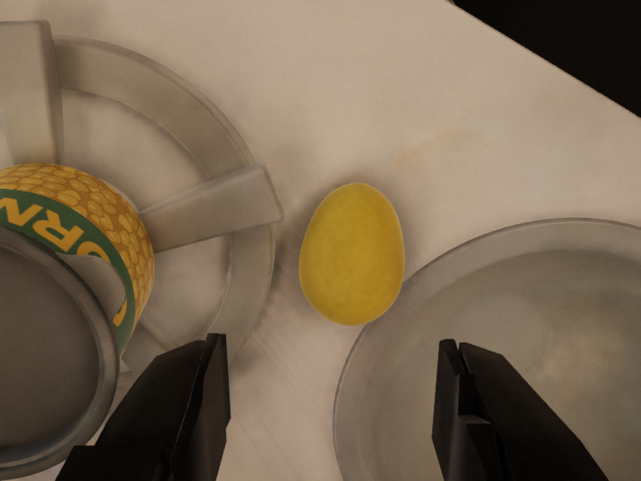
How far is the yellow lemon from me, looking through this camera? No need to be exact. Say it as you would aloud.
Seven inches.

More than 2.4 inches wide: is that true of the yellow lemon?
No.

